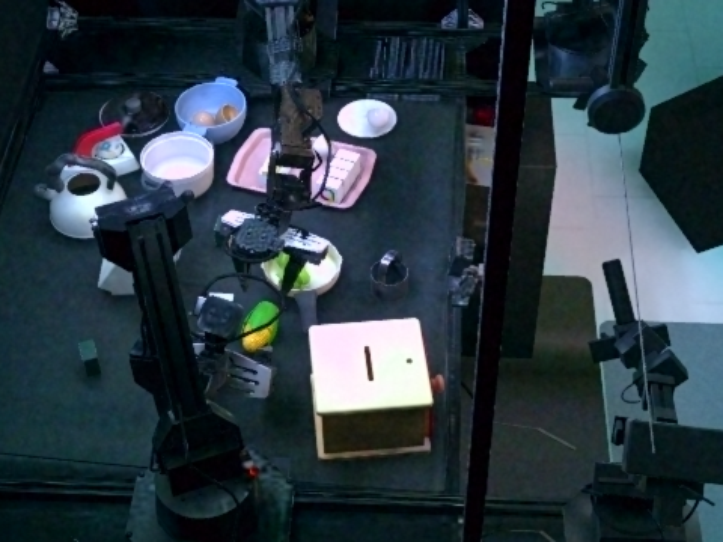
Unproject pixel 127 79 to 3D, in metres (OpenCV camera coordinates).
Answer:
(-0.413, -0.339, 2.267)

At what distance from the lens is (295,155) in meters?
1.738

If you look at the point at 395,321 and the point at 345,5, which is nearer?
the point at 395,321

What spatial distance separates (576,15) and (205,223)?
711 millimetres

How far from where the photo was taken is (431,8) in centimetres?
239.0

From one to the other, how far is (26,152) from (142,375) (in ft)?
2.419

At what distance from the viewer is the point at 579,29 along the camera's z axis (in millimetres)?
2183

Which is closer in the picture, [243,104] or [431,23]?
[243,104]

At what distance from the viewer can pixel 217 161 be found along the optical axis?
213.5cm

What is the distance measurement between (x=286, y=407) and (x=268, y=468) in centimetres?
13.2

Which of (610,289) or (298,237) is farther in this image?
(298,237)

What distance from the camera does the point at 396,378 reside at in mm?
1668

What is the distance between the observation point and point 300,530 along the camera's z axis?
5.385 feet

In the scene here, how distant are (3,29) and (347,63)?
0.600 m

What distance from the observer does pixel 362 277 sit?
1.947 meters

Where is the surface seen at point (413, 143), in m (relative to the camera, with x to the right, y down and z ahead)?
(0.087, -0.212, 2.160)

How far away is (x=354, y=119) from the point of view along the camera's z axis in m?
2.202

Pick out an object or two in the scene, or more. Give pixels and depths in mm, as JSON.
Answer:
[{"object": "white kettle", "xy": [73, 211], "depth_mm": 1977}, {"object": "blue pot", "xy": [195, 100], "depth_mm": 2202}, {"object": "small grey biscuit cutter", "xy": [387, 291], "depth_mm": 1896}]
